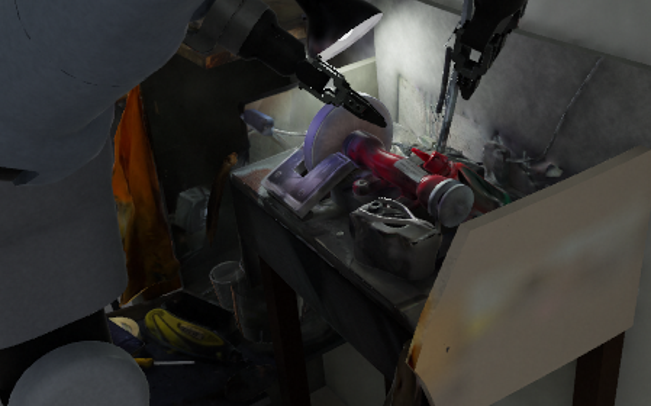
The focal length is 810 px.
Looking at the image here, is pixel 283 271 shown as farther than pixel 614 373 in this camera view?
Yes

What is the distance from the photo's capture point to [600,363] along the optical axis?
1043 mm

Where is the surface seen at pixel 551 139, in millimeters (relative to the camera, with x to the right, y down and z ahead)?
(280, -78, 998)

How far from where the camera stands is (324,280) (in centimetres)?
106.9

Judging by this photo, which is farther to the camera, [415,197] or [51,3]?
[415,197]

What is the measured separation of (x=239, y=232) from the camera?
1.29 m

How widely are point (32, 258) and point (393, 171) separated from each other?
1.545ft

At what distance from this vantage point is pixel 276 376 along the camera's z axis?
1.44 meters

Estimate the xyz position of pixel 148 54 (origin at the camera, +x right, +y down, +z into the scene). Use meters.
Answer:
(-0.087, -0.073, 0.395)

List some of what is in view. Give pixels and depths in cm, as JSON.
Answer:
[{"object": "metal nippers", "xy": [418, 224], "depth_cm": 93.7}, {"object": "tool rest plate", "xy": [303, 190], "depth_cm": 108.7}, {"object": "black lamp shade", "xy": [339, 10], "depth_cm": 114.7}, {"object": "grey metal block", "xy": [402, 251], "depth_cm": 94.4}]

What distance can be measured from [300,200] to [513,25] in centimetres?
39.7

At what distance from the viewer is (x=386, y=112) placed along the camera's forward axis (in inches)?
45.15

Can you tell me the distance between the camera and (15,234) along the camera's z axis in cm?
73.0

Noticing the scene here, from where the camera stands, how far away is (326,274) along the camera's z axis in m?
1.06

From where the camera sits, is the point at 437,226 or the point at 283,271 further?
the point at 283,271

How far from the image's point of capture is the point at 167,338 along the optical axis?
1.54m

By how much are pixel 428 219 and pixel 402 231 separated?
11.7 centimetres

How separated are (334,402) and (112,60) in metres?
1.72
